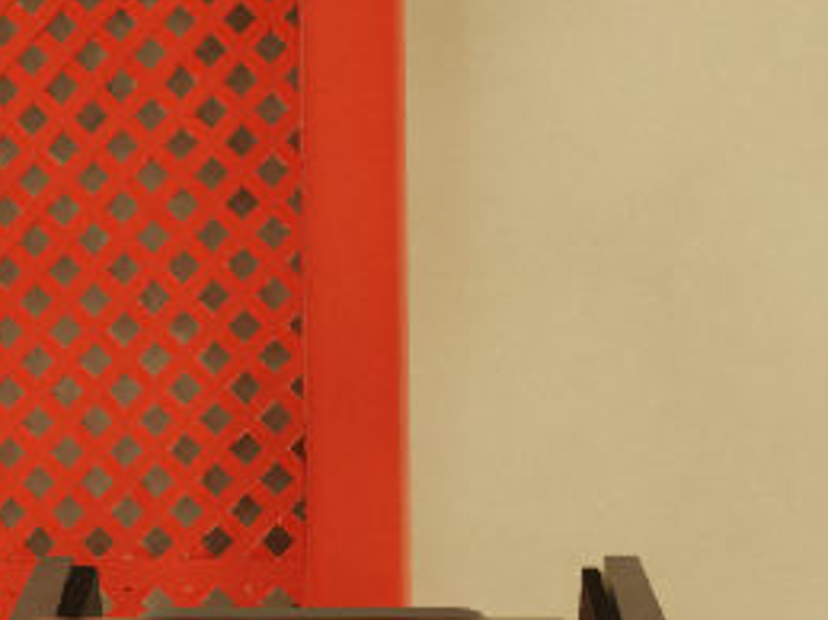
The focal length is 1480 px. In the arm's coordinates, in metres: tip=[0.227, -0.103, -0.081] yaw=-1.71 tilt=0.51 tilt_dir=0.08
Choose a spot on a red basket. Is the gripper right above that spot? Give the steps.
Red basket: at (356, 378)
Going straight down, the gripper lands at: (358, 598)
Gap right in the image ≈ 0.000 m
Gap up in the image ≈ 0.029 m
Image right, in the arm's axes = (cos(yaw), sin(yaw)) = (cos(-1.71), sin(-1.71)) = (-0.139, -0.990)
Image up, in the arm's axes = (-sin(yaw), cos(yaw)) = (0.990, -0.139)
Move = gap right × image right + gap up × image up = 0.000 × (-0.139, -0.990) + 0.029 × (0.990, -0.139) = (0.029, -0.004) m
Target = tip + move = (0.227, -0.103) + (0.029, -0.004) = (0.256, -0.107) m
Distance to move = √(0.029² + (-0.004)²) = 0.029 m
Lined up (within 0.02 m)? 0.029 ≥ 0.02, so no
